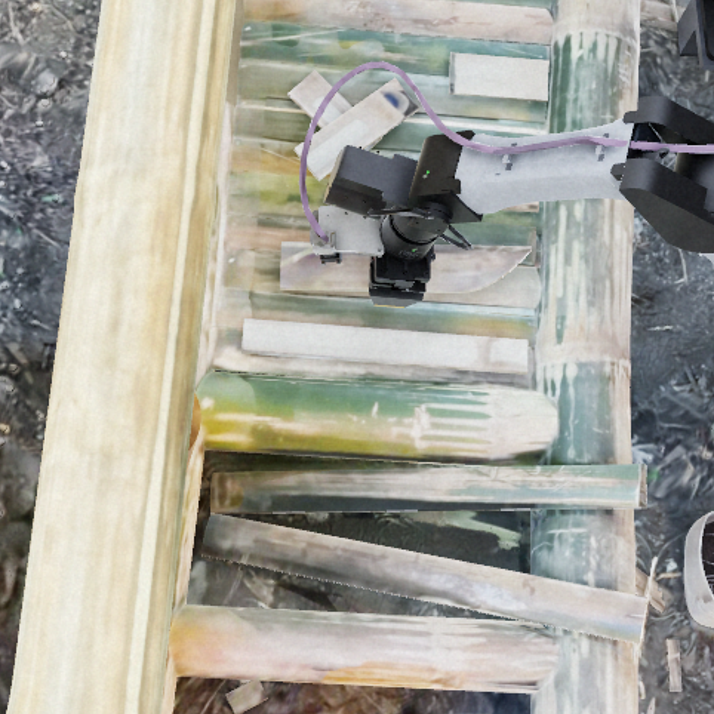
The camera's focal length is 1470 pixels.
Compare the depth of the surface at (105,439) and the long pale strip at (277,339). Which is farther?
The long pale strip at (277,339).
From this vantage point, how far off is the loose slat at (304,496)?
1.63 m.
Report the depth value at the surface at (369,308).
1.66 m.
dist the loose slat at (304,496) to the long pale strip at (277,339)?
0.18 m.
